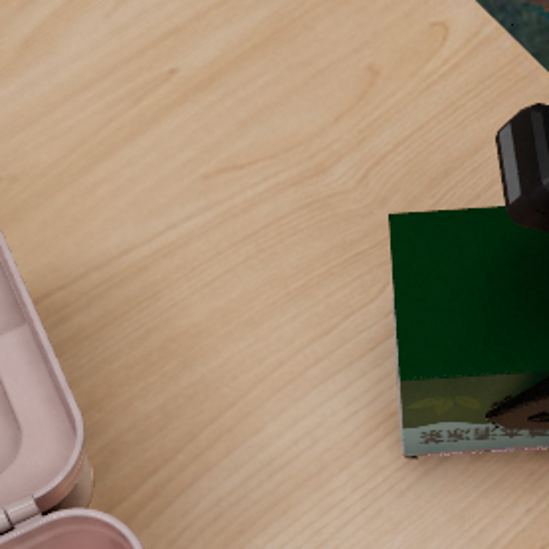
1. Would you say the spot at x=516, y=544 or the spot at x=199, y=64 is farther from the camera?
That would be the spot at x=199, y=64.
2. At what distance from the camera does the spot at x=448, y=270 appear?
0.665 meters from the camera.
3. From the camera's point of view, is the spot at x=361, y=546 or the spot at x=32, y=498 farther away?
the spot at x=361, y=546
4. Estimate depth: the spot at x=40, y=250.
Approximately 0.775 meters.
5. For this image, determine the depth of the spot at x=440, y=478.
Estimated at 0.706 meters.
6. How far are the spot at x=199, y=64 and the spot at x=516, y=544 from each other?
0.277 meters
